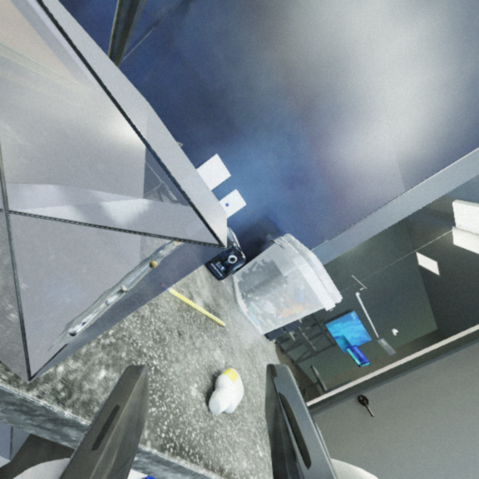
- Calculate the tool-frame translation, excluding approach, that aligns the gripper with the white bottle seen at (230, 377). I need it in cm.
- The gripper should go 2.3 centimetres to the right and 15.9 centimetres down.
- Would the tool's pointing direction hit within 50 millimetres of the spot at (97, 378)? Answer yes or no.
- No.
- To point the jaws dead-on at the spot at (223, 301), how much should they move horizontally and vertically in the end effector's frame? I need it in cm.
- The in-plane displacement from the gripper axis to the spot at (223, 301) amounts to 1.9 centimetres to the right and 14.9 centimetres down.
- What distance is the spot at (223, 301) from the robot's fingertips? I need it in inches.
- Something like 16.7 inches.
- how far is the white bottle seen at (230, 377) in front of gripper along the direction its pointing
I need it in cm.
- 17.6 centimetres from the fingertips.
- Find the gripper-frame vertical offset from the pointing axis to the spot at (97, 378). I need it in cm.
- For the arm to point straight at the spot at (97, 378), its up/down shift in the end effector's frame is 6.5 centimetres down.
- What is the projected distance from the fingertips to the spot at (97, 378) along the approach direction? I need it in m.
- 0.073 metres from the fingertips.
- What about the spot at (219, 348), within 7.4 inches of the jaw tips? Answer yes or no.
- No.
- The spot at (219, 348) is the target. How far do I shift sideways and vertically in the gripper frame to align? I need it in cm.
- The sideways and vertical offset from the gripper's axis to the spot at (219, 348) is 0.9 centimetres to the right and 16.7 centimetres down.
